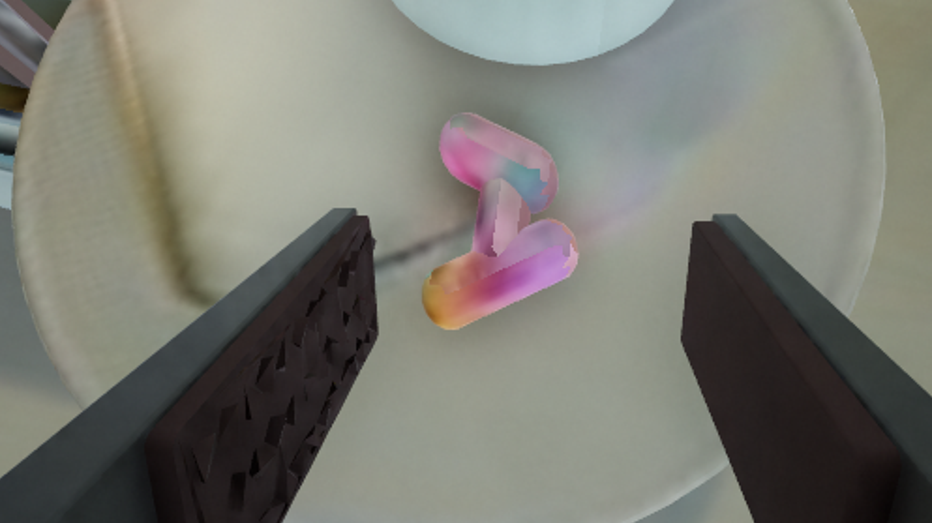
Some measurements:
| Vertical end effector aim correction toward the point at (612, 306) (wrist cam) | Down. |
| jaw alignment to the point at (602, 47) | Right 1.4 centimeters, up 3.0 centimeters. |
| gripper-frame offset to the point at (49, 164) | Left 10.1 centimeters, up 0.7 centimeters, forward 4.3 centimeters. |
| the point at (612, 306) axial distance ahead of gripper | 2.4 centimeters. |
